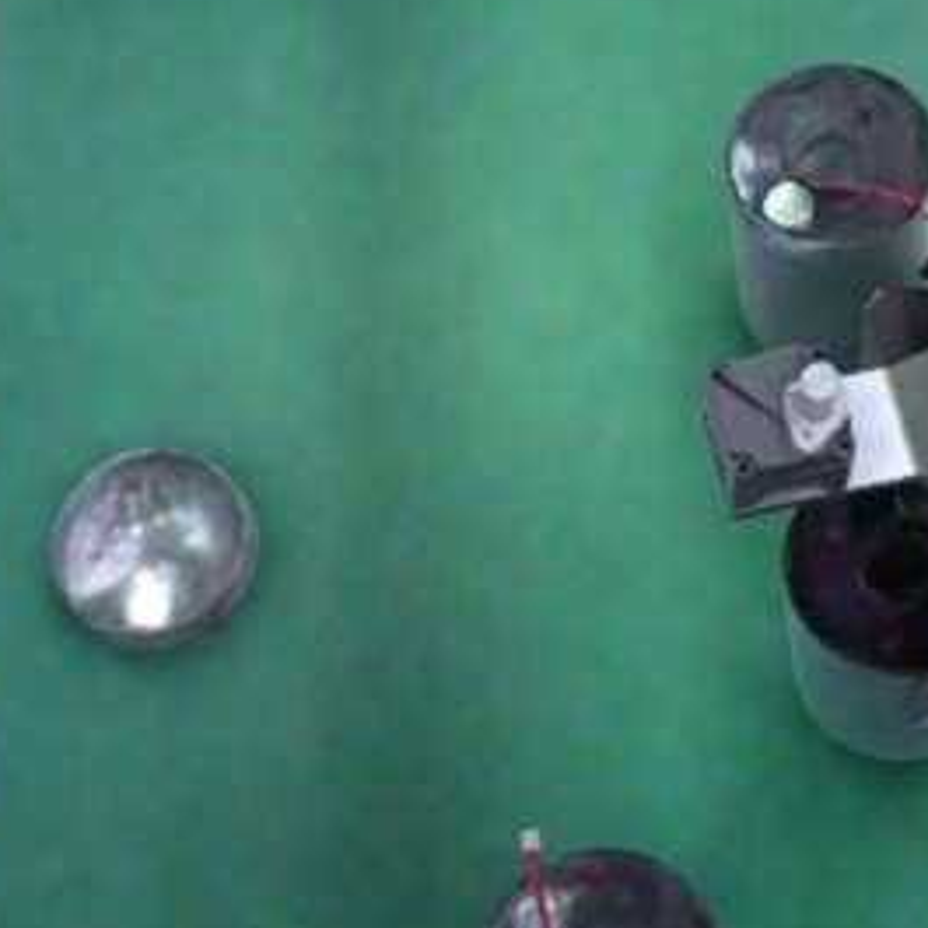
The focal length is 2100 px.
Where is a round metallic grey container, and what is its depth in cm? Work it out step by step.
Location: (173, 579)
Opposite edges: (73, 610), (237, 487)
Size in pixels = √((237 - 73)² + (610 - 487)²) = 205 px
Real size ≈ 5.9 cm
Distance from the camera = focal length · real size / size in pixels = 2100 · 5.9 / 205 = 60.4 cm
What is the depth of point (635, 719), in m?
0.603
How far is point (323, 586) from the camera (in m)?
0.627
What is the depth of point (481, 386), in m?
0.647
